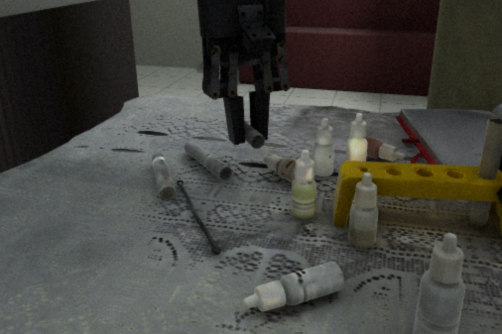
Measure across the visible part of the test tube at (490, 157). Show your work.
Actual span ≈ 5.4 cm
Endpoints: (486, 179), (498, 119)
Span in pixels = √((498 - 486)² + (179 - 119)²) = 61 px
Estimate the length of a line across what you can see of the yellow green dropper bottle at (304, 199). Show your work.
Actual span ≈ 3.6 cm
Endpoints: (304, 182), (304, 218)
Span in pixels = 218 - 182 = 36 px
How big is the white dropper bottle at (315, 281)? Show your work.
Actual span ≈ 4.6 cm
Endpoints: (284, 291), (342, 274)
Span in pixels = √((342 - 284)² + (291 - 274)²) = 60 px
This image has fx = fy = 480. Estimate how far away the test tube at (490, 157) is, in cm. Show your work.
Depth = focal length × actual span / span in pixels = 480 × 5.4 / 61 = 42.5 cm
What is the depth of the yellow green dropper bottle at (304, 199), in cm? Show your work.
Depth = focal length × actual span / span in pixels = 480 × 3.6 / 36 = 48.0 cm
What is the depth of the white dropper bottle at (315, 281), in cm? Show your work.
Depth = focal length × actual span / span in pixels = 480 × 4.6 / 60 = 36.8 cm
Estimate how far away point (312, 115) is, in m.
0.74
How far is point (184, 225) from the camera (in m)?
0.45
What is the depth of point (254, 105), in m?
0.55
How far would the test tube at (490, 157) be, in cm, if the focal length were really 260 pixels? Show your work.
Depth = focal length × actual span / span in pixels = 260 × 5.4 / 61 = 23.0 cm
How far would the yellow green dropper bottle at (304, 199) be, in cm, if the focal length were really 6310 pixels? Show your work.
Depth = focal length × actual span / span in pixels = 6310 × 3.6 / 36 = 631.0 cm
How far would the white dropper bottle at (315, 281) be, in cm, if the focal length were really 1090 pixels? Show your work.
Depth = focal length × actual span / span in pixels = 1090 × 4.6 / 60 = 83.6 cm
